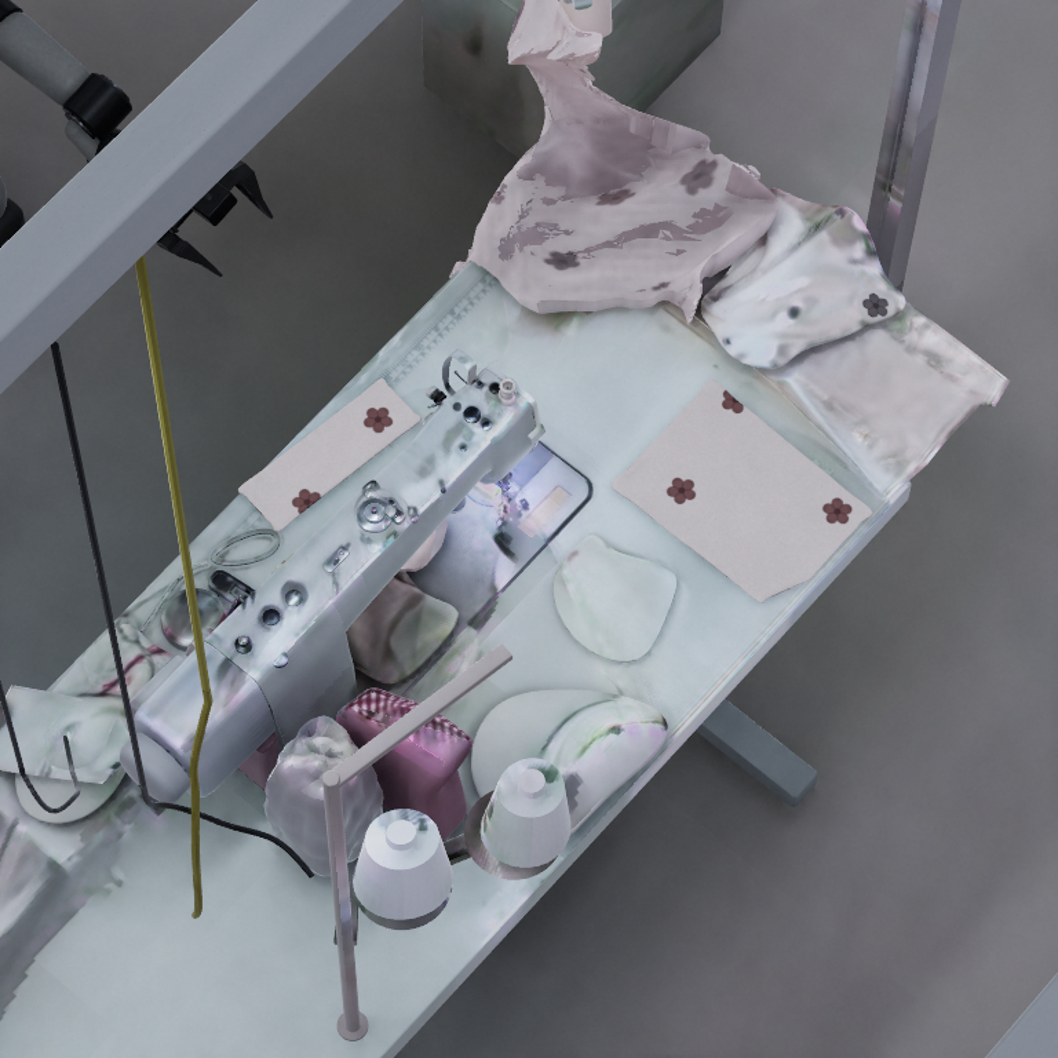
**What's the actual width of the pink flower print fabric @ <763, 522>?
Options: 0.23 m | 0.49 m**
0.23 m

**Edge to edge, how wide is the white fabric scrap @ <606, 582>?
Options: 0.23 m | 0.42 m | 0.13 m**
0.13 m

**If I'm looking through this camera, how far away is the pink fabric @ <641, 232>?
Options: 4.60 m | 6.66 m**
4.60 m

